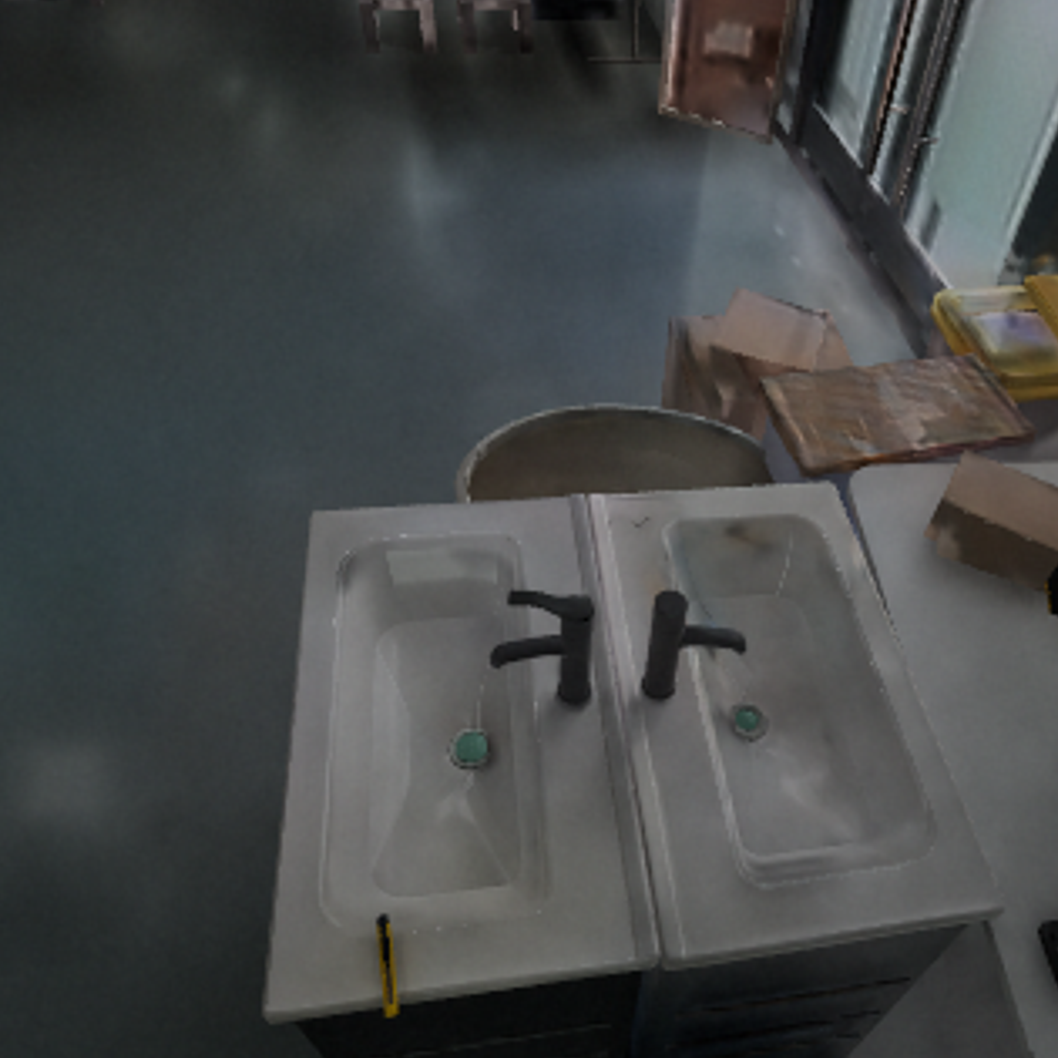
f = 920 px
| the white sink at (804, 700) width estimate | 0.40 m |
